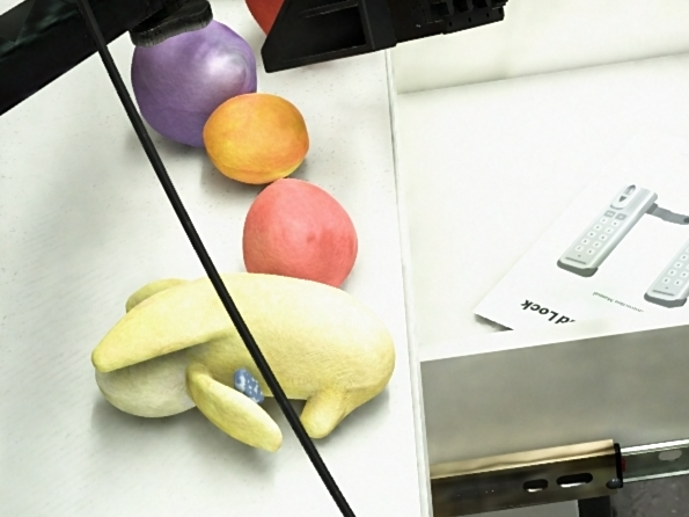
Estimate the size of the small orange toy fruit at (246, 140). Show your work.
Real size: about 5.2 cm
Edges: (207, 150), (305, 126)
Size in the image = sqrt((305 - 207)^2 + (150 - 126)^2) = 101 px
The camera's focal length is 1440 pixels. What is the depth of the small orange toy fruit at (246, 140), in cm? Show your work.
Depth = focal length * real size / size in the image = 1440 * 5.2 / 101 = 74.1 cm
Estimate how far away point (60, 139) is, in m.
0.805
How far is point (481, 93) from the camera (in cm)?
107.7
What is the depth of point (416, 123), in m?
1.056
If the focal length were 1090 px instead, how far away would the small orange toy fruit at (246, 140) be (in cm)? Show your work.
Depth = focal length * real size / size in the image = 1090 * 5.2 / 101 = 56.1 cm
